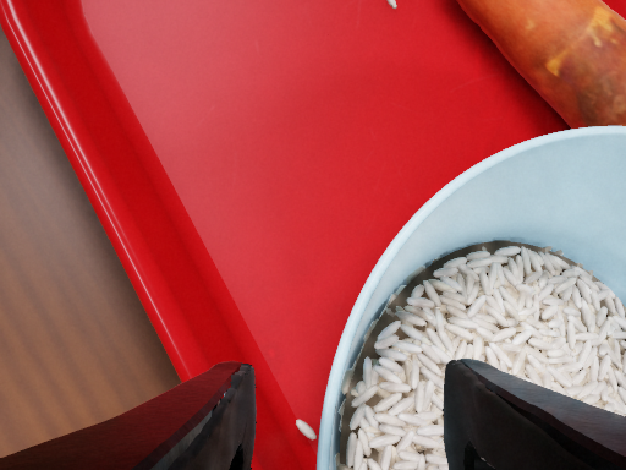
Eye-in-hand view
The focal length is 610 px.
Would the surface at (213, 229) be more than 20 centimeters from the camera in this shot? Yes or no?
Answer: No.
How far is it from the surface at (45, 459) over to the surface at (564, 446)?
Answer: 4.1 centimeters.
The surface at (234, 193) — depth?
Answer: 14.3 centimeters.
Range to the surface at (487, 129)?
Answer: 16.0 centimeters.
